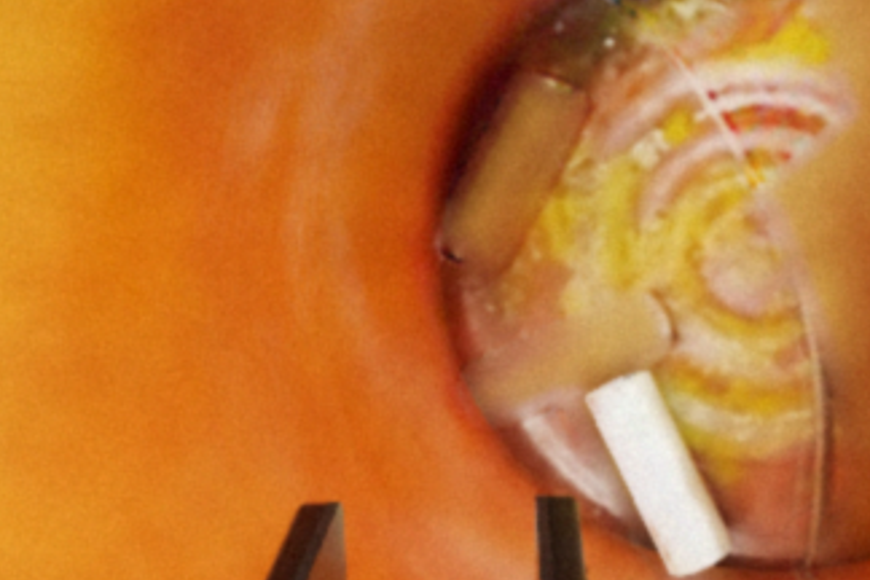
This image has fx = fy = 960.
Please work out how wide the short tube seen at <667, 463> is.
2.2 centimeters wide.

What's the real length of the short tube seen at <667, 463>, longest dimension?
That's around 6.3 centimeters.

